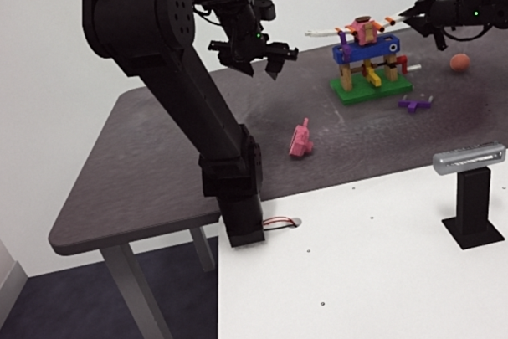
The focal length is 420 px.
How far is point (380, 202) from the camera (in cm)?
66.4
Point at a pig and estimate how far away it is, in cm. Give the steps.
Pixel: (363, 25)
Edges: (355, 18), (373, 44)
Size in pixels = sqrt((373 - 355)**2 + (44 - 18)**2) = 32 px
Actual size ~ 7.2 cm
Depth = focal length * actual size / size in pixels = 420 * 7.2 / 32 = 94.5 cm
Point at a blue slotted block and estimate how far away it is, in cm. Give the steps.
Pixel: (376, 49)
Edges: (333, 56), (400, 41)
Size in pixels = sqrt((400 - 333)**2 + (56 - 41)**2) = 69 px
Actual size ~ 15.5 cm
Depth = focal length * actual size / size in pixels = 420 * 15.5 / 69 = 94.3 cm
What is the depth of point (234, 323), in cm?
51.2
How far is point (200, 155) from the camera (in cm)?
57.2
